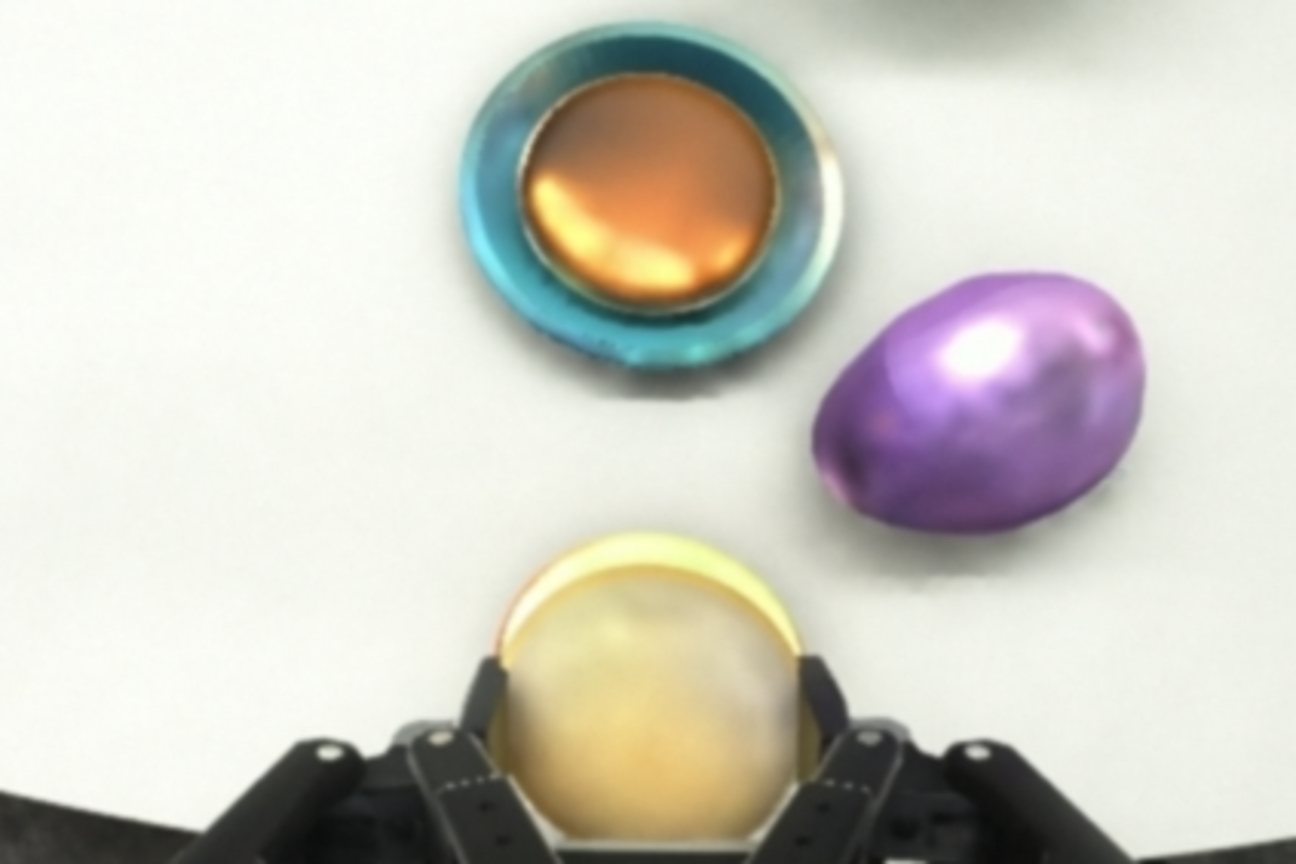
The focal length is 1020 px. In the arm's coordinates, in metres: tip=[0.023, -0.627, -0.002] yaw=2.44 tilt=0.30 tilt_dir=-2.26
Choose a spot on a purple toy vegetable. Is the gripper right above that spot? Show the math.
Purple toy vegetable: at (945, 387)
Where the gripper would land: (651, 679)
Error right in the image ≈ 0.062 m
Error up in the image ≈ 0.064 m
Image right, in the arm's axes = (cos(yaw), sin(yaw)) = (cos(2.44), sin(2.44)) = (-0.764, 0.645)
Image up, in the arm's axes = (-sin(yaw), cos(yaw)) = (-0.645, -0.764)
Move = error right × image right + error up × image up = 0.062 × (-0.764, 0.645) + 0.064 × (-0.645, -0.764) = (-0.089, -0.009) m
Target = tip + move = (0.023, -0.627) + (-0.089, -0.009) = (-0.066, -0.636) m
Length of the move = √((-0.089)² + (-0.009)²) = 0.089 m
Lined up (within 0.02 m)? 0.089 ≥ 0.02, so no
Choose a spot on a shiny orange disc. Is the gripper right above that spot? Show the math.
Shiny orange disc: at (690, 163)
Where the gripper would land: (651, 679)
Error right in the image ≈ 0.010 m
Error up in the image ≈ 0.128 m
Image right, in the arm's axes = (cos(yaw), sin(yaw)) = (cos(2.44), sin(2.44)) = (-0.764, 0.645)
Image up, in the arm's axes = (-sin(yaw), cos(yaw)) = (-0.645, -0.764)
Move = error right × image right + error up × image up = 0.010 × (-0.764, 0.645) + 0.128 × (-0.645, -0.764) = (-0.090, -0.091) m
Target = tip + move = (0.023, -0.627) + (-0.090, -0.091) = (-0.067, -0.718) m
Length of the move = √((-0.090)² + (-0.091)²) = 0.128 m
Lined up (within 0.02 m)? 0.128 ≥ 0.02, so no
